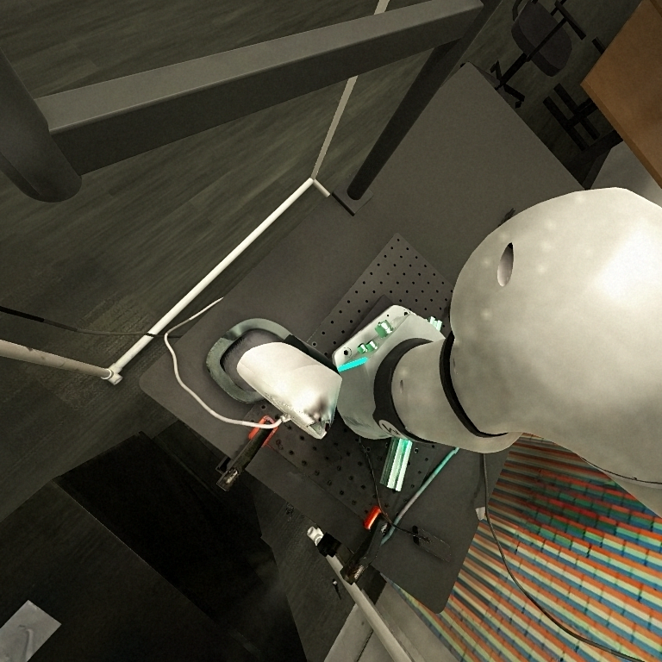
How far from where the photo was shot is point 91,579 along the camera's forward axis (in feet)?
1.19

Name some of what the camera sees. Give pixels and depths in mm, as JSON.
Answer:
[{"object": "corded electronic gadget", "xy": [268, 372], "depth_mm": 263}]

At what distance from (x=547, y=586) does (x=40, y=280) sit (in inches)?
79.62

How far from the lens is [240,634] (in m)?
0.42

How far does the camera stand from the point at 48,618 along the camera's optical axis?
34.2 centimetres

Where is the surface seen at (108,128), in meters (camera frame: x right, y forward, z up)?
(-0.114, 0.152, 0.104)

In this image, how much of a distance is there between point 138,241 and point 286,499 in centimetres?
137.8

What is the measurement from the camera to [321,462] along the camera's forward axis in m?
0.46

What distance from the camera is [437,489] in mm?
527

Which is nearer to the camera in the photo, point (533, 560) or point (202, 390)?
point (202, 390)

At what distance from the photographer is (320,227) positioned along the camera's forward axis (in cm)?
55.4

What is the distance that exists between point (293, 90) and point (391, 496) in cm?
53.3

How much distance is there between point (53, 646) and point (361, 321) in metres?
0.55

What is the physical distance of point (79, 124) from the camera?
5.60 inches

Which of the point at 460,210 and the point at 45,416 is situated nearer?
the point at 460,210

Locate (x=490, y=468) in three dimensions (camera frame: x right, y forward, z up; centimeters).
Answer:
(30.8, 57.3, -26.5)

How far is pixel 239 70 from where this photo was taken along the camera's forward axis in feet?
0.58

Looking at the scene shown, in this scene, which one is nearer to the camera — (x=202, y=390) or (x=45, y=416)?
(x=202, y=390)
